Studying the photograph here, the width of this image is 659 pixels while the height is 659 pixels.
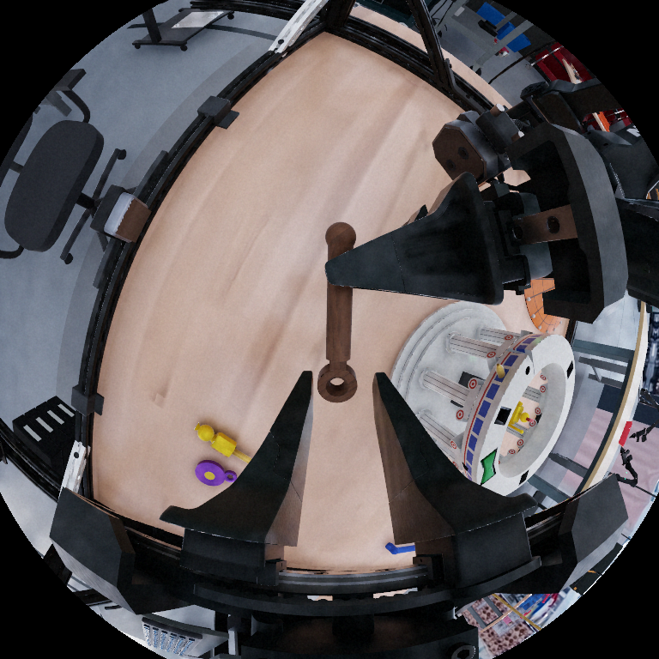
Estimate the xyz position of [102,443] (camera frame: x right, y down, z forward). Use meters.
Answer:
(-0.301, 0.151, 0.215)

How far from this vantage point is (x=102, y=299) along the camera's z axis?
0.626 ft

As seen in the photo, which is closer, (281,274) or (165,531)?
(165,531)

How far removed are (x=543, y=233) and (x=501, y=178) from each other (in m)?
0.112

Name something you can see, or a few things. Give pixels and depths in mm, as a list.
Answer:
- white curved block (494, 392): 170 mm
- brown rafter (337, 331): 125 mm
- capital (472, 396): 194 mm

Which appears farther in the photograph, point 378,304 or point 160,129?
point 160,129

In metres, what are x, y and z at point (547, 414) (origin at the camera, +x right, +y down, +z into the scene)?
(0.269, 0.105, 0.219)

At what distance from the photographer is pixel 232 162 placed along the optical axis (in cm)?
21.9

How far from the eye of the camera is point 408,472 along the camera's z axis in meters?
0.065

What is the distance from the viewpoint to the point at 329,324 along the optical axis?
0.127 meters

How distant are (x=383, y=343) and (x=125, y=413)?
32.2 cm

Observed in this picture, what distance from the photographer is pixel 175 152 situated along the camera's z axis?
0.617ft

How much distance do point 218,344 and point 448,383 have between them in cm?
23.7

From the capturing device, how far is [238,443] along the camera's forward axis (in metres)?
0.258

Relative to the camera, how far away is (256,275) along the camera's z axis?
0.795ft

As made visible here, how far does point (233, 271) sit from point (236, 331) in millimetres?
61

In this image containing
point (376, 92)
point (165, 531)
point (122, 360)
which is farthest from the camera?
point (376, 92)

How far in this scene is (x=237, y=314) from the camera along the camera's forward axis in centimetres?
24.3
